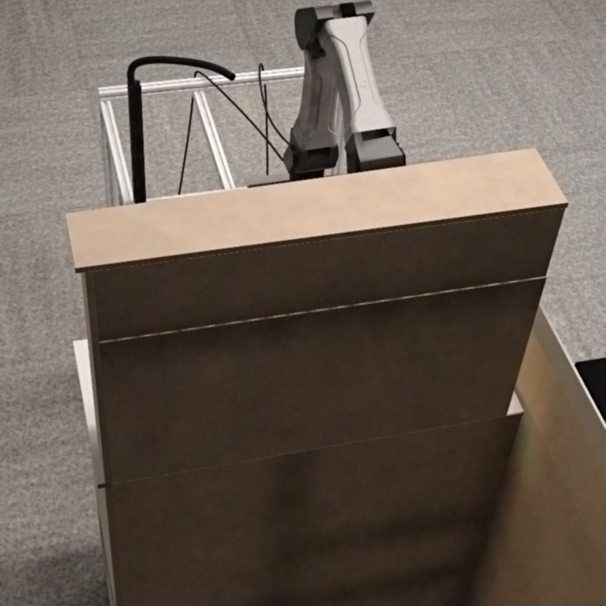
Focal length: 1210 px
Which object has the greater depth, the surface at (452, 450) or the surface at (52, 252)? The surface at (52, 252)
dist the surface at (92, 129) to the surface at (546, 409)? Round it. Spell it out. One hundred ninety-three centimetres
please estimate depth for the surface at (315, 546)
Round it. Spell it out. One hundred ninety-nine centimetres
